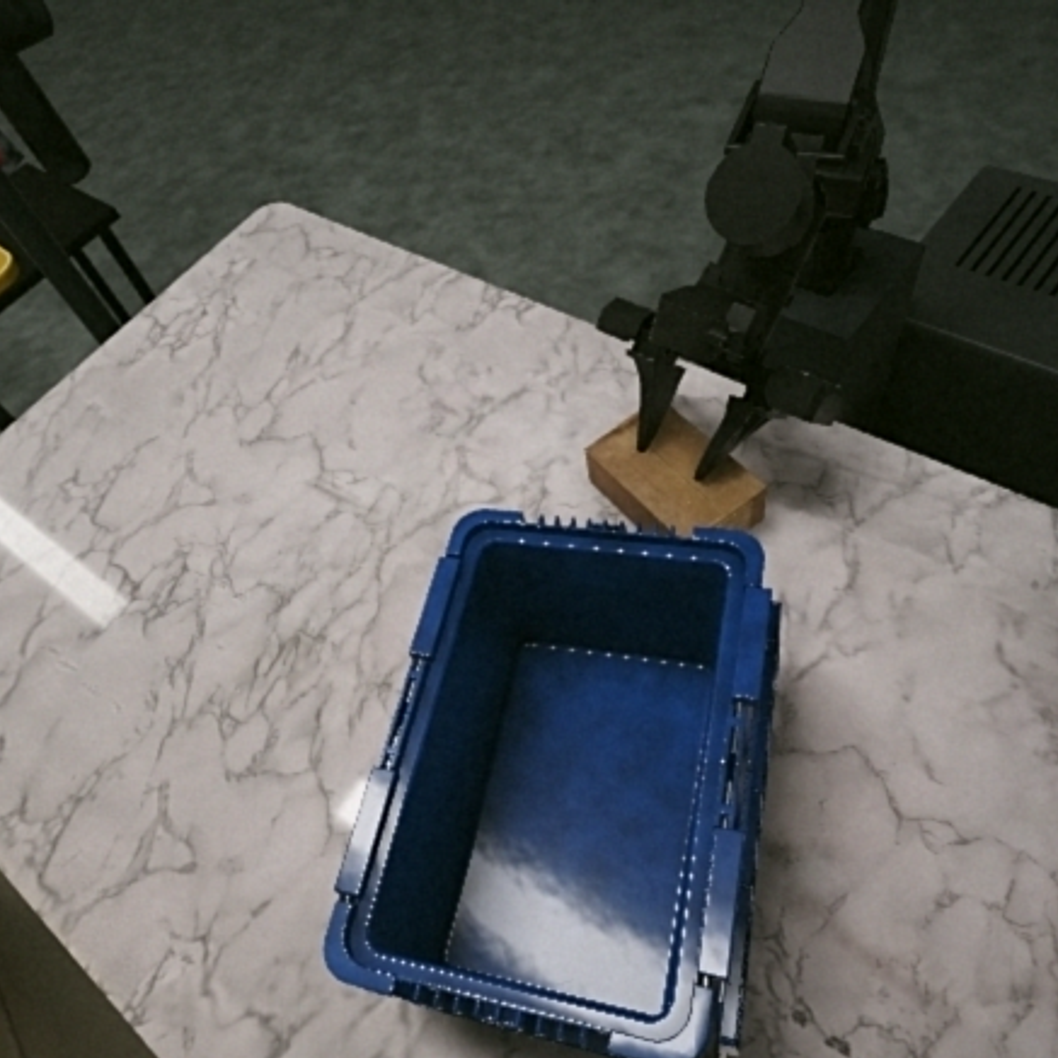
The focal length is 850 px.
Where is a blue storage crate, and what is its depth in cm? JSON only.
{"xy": [497, 812], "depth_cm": 60.4}
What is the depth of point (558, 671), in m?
0.65
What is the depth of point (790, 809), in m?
0.57
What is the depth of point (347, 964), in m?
0.44
